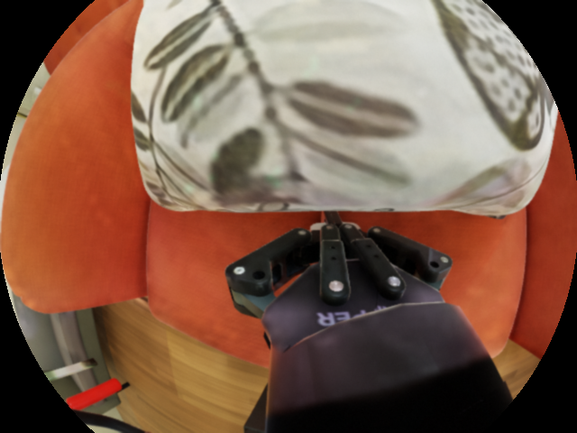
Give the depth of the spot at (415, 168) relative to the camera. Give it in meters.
0.063

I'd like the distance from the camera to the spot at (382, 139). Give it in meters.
0.058

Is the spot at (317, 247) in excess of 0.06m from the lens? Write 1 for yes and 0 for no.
1

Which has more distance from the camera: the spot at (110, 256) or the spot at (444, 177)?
spot at (110, 256)

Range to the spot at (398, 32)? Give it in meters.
0.036

